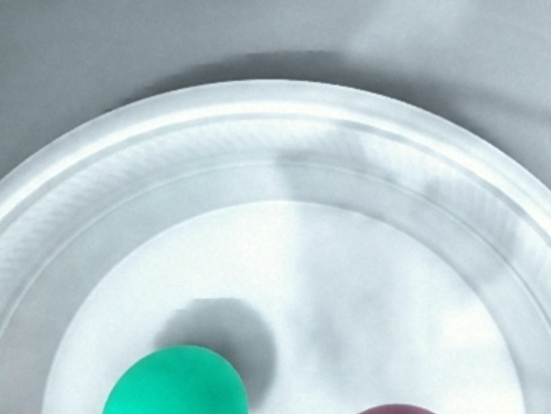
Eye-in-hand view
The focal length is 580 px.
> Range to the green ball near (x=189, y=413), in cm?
16.4 cm
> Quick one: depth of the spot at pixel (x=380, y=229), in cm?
18.3 cm
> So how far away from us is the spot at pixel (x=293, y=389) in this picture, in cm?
19.5 cm
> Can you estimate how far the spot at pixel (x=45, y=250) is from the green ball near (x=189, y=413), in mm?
65 mm
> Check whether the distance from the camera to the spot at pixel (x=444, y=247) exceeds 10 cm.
Yes
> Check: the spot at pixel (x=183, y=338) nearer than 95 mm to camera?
No
